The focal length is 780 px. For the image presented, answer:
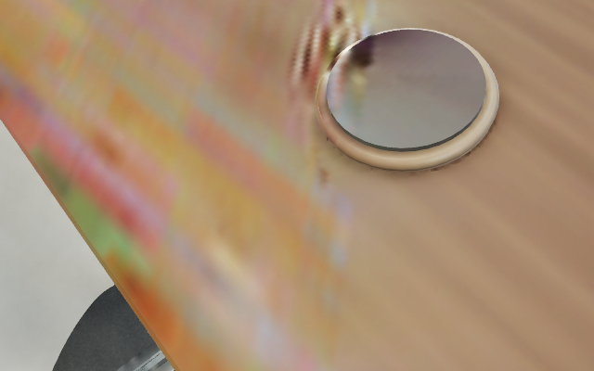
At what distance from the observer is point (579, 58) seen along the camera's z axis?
0.676 ft

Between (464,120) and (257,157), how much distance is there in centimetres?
5.3

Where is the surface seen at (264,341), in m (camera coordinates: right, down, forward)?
(-0.007, 0.035, 0.173)

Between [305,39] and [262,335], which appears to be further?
[305,39]

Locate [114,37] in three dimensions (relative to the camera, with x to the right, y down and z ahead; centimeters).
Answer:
(-5.6, -4.5, 23.7)

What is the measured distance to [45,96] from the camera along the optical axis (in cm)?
22.7

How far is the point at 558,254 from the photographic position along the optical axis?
17.4 cm

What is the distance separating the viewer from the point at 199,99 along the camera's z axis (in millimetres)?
217

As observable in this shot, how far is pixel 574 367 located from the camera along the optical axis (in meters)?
0.159

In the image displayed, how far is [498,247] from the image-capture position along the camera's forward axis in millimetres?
178

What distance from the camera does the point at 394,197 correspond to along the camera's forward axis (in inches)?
7.46

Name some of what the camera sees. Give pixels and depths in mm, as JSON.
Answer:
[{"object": "round disc", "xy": [398, 127], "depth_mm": 194}]

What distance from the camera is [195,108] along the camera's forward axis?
216 mm

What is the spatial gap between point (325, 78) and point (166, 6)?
0.064m

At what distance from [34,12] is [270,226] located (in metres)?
0.118

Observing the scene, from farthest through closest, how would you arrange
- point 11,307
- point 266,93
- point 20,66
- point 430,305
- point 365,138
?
point 11,307 > point 20,66 > point 266,93 > point 365,138 > point 430,305

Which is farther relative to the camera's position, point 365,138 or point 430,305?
point 365,138

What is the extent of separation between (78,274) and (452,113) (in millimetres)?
375
